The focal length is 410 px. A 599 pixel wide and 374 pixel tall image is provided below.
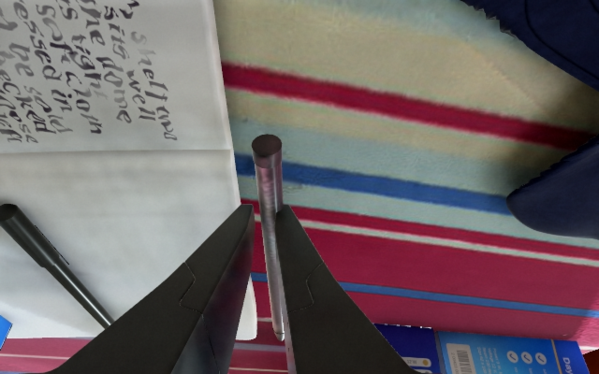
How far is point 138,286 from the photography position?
222 mm

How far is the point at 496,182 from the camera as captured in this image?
0.543ft

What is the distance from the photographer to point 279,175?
114 millimetres

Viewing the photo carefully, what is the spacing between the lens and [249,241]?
0.122 metres

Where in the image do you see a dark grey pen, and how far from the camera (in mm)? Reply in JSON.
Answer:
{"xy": [29, 237], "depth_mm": 171}

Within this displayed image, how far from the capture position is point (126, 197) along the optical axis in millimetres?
160

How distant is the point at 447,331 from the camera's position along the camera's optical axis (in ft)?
0.976

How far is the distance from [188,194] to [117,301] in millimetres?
119

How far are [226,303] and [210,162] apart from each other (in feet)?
0.199

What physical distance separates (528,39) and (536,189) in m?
0.055

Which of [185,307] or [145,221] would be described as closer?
[185,307]

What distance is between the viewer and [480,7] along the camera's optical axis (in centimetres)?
10.3

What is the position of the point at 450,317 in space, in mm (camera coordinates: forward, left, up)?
(278, -102, -88)

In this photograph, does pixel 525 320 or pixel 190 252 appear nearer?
pixel 190 252

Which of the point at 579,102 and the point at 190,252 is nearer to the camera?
the point at 579,102

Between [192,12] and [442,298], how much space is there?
0.726ft

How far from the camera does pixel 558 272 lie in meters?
0.226

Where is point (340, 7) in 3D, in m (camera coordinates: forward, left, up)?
(0.109, -0.011, 0.047)
